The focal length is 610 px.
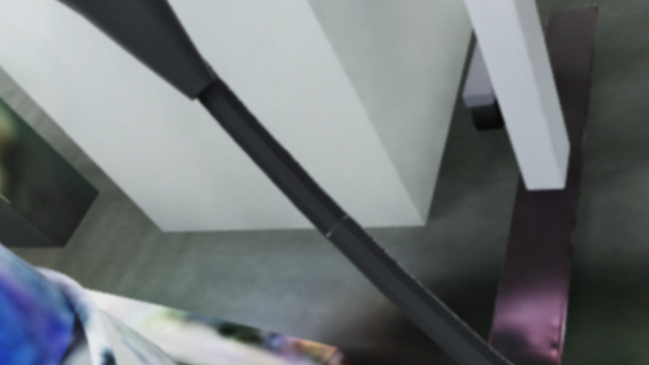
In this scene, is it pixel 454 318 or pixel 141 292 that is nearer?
pixel 454 318

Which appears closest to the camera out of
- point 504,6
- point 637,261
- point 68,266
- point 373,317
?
point 504,6

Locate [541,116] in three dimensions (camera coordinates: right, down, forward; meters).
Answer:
(0.258, -0.078, 0.735)

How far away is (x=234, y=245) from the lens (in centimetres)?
109.2

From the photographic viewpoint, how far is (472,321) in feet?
2.60

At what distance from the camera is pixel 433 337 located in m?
0.14

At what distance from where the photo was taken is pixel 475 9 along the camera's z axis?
649 mm

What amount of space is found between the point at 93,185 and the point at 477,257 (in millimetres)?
973

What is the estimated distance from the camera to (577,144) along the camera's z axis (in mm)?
863

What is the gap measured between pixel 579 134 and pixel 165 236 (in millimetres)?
767

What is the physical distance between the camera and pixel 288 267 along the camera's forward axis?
1.00 metres

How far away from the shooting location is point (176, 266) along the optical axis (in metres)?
1.12

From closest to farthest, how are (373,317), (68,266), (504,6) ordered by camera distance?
(504,6)
(373,317)
(68,266)

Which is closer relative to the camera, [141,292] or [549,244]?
[549,244]

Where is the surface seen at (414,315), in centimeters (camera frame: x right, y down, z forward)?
(2.0, 3.0, 13.9)

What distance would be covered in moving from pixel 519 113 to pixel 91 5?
67.2 centimetres

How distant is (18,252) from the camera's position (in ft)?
4.59

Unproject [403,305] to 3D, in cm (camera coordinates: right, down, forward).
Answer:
(1.8, 2.8, 13.9)

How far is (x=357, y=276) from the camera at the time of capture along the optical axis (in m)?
0.92

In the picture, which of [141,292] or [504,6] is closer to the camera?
[504,6]

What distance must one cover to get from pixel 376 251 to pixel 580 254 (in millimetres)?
726

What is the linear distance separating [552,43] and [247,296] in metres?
0.65

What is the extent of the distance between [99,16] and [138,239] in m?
1.15
